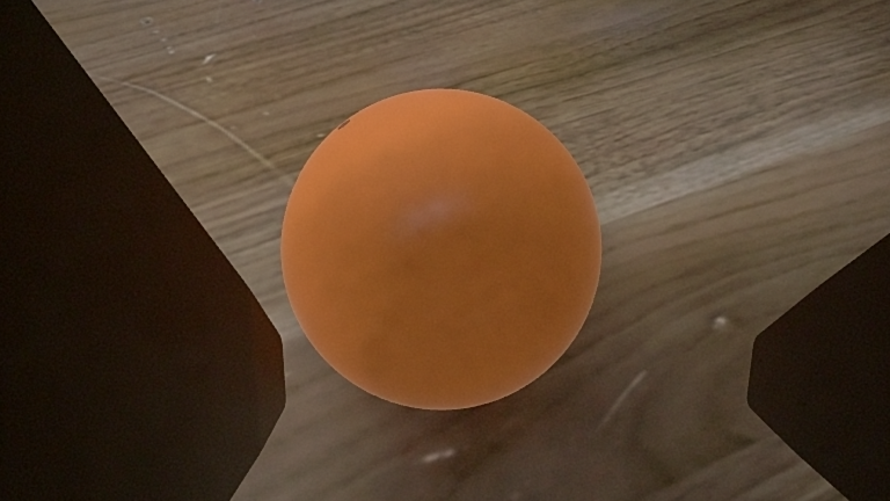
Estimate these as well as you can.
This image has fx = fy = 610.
Question: How far does the TCP still need to travel forward to reach the level of the orange ball? No need to be exact.
Answer: 2cm

Question: Is the surface at 664,118 at a distance of less than 30cm from the tips of the gripper fingers? Answer yes or no.
Answer: Yes

Question: How far do I need to slide sideways to line up with the surface at 805,7? No need to be exact.
Answer: Right 14cm

Question: gripper pushed 9.1cm where it points... still short of the surface at 805,7? Answer yes or no.
Answer: Yes

Question: Would the gripper still be short of the surface at 531,220 after advancing 1cm in the direction it points? Answer yes or no.
Answer: Yes

Question: Would the tool's pointing direction hit within 1cm of the orange ball? Answer yes or no.
Answer: No

Question: To aim at the surface at 531,220, where should the TCP go, across and up or down? No need to be exact.
Answer: Right 0cm, then up 2cm

